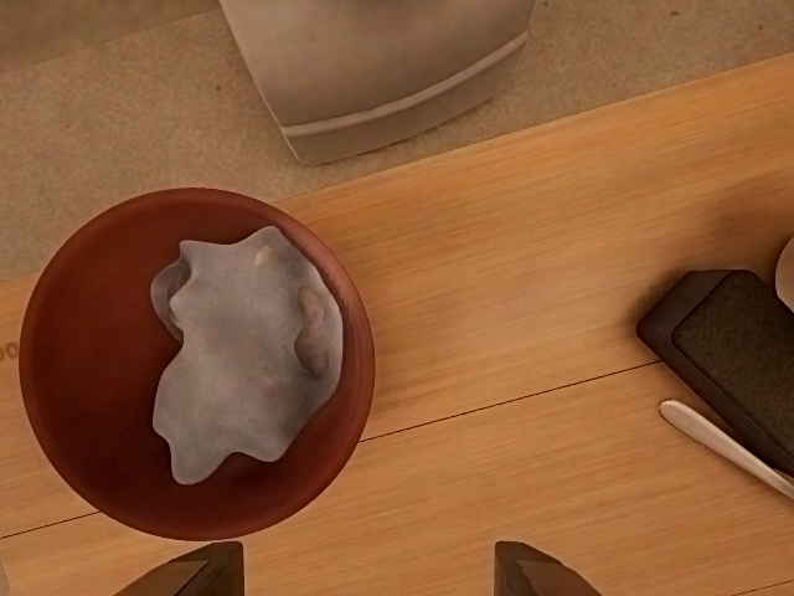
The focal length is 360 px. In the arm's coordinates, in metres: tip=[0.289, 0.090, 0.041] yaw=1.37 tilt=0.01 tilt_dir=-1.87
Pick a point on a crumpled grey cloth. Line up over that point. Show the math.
Crumpled grey cloth: pixel (258, 402)
Spot straight below the gripper: (385, 401)
Offset right in the image ≈ -0.047 m
Offset up in the image ≈ 0.021 m
Image right, in the arm's axes = (cos(yaw), sin(yaw)) = (cos(1.37), sin(1.37)) = (0.199, 0.980)
Image up, in the arm's axes = (-sin(yaw), cos(yaw)) = (-0.980, 0.199)
Move = offset right * image right + offset up * image up = -0.047 * (0.199, 0.980) + 0.021 * (-0.980, 0.199) = (-0.030, -0.042) m
Target = tip + move = (0.289, 0.090) + (-0.030, -0.042) = (0.259, 0.048) m
Distance to move = sqrt((-0.030)^2 + (-0.042)^2) = 0.052 m
Already lined up (within 0.02 m)? 0.052 >= 0.02, so no
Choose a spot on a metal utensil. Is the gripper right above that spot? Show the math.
Metal utensil: pixel (720, 442)
Spot straight below the gripper: (385, 401)
Offset right in the image ≈ 0.185 m
Offset up in the image ≈ -0.022 m
Image right, in the arm's axes = (cos(yaw), sin(yaw)) = (cos(1.37), sin(1.37)) = (0.199, 0.980)
Image up, in the arm's axes = (-sin(yaw), cos(yaw)) = (-0.980, 0.199)
Move = offset right * image right + offset up * image up = 0.185 * (0.199, 0.980) + (-0.022) * (-0.980, 0.199) = (0.058, 0.177) m
Target = tip + move = (0.289, 0.090) + (0.058, 0.177) = (0.347, 0.267) m
Distance to move = sqrt(0.058^2 + 0.177^2) = 0.186 m
Lined up (within 0.02 m)? 0.186 >= 0.02, so no
